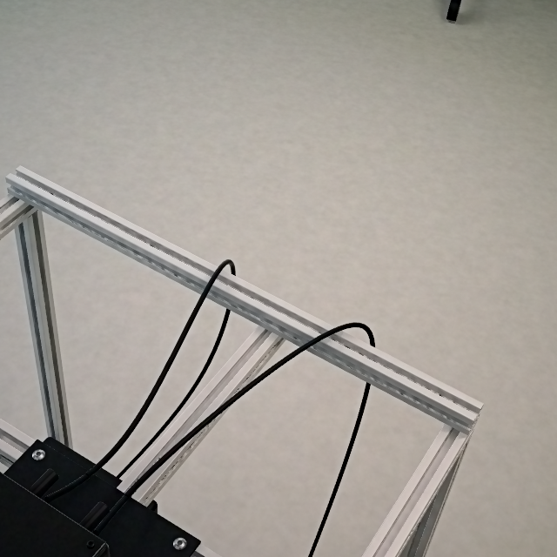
From where this photo was taken, how far away is point (166, 264)?
83.1 cm

which one closer to camera, point (225, 390) or point (2, 397)?
point (225, 390)

camera distance: point (266, 481) less than point (186, 422)? Return a boolean.
false

the depth at point (117, 529)?
65.2 cm

What's the z-distance of point (107, 234) from the camera?
85.2 cm

Distance between point (117, 529) and point (166, 264) please
25.2 cm

need distance point (2, 397) to point (266, 481)
45.4 cm

Length of the straight line joining point (225, 390) and point (186, 422)?
4.0 cm

